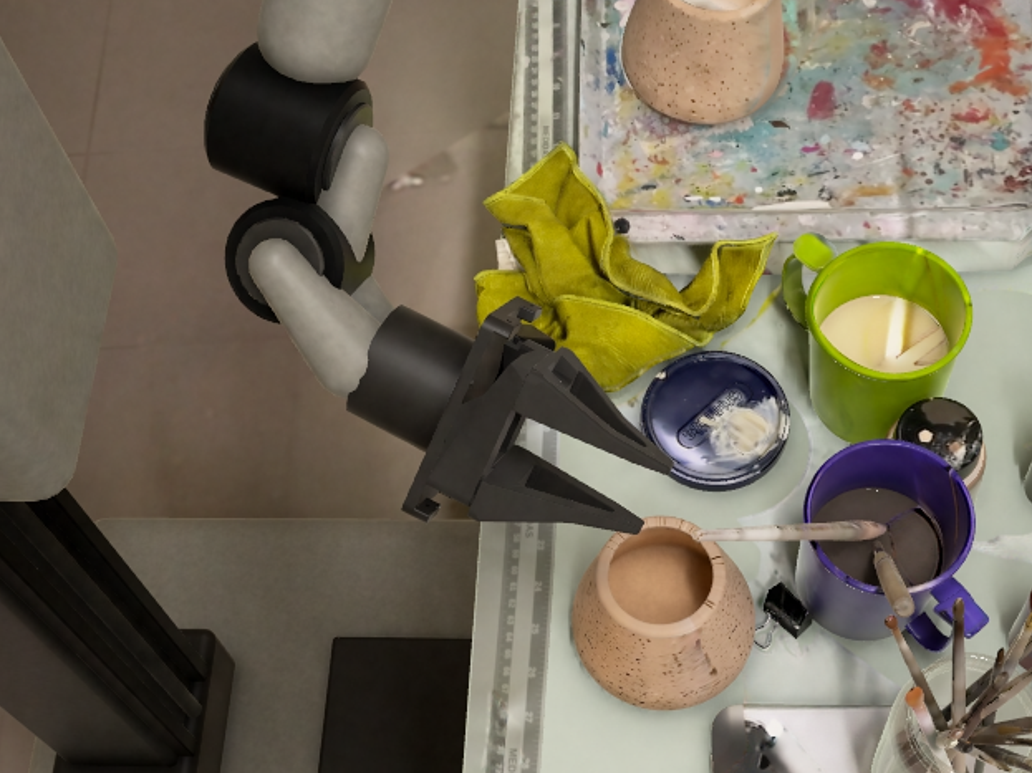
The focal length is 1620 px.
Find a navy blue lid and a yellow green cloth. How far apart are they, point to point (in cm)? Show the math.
Navy blue lid: at (704, 411), depth ≈ 95.0 cm
Yellow green cloth: at (557, 260), depth ≈ 97.4 cm
Difference in the image plane ≈ 12.5 cm
Depth difference = 97.4 - 95.0 = 2.4 cm
Distance = √(difference in the image plane² + depth difference²) = √(12.5² + 2.4²) = 12.7 cm
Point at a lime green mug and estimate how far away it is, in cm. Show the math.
Pixel: (863, 326)
Edge pixels: (810, 345), (971, 301)
Size in the image = √((971 - 810)² + (345 - 301)²) = 167 px
Physical size ≈ 9.0 cm
Distance from the camera = focal length × physical size / size in the image = 1620 × 9.0 / 167 = 87.3 cm
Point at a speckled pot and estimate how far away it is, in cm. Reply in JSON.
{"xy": [641, 616], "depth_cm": 89.3}
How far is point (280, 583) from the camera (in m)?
1.576
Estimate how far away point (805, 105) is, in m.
1.056
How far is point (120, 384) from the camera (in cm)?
193.7
